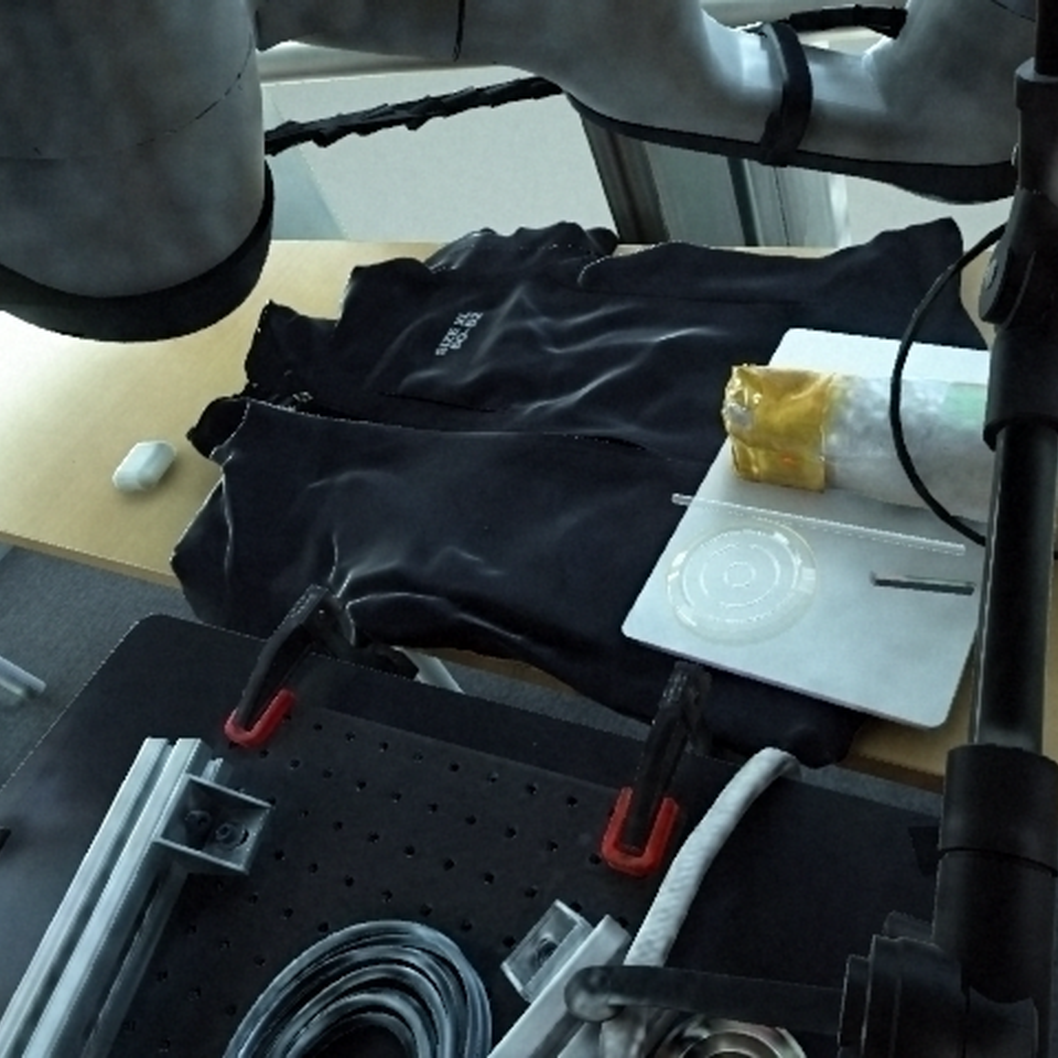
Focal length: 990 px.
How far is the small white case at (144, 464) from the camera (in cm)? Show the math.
True size ≈ 5.5 cm
Edge pixels: (127, 488), (163, 440)
Size in the image = √((163 − 127)² + (488 − 440)²) = 60 px
Depth = focal length × true size / size in the image = 990 × 5.5 / 60 = 90.8 cm
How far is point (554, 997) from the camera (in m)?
0.416
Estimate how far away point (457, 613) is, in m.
0.664
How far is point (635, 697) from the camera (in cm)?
60.3
